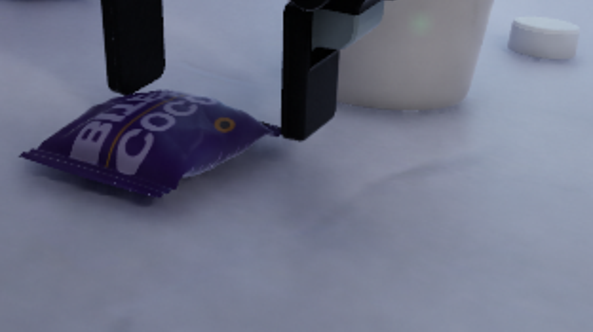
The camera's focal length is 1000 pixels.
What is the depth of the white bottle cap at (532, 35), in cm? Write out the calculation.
Actual size ≈ 2.8 cm
Endpoints: (509, 32), (577, 43)
Apparent size = √((577 − 509)² + (43 − 32)²) = 69 px
Distance from the camera = focal length × actual size / apparent size = 1000 × 2.8 / 69 = 40.6 cm
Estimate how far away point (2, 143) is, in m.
0.28
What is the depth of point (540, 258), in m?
0.24
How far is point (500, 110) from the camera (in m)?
0.35
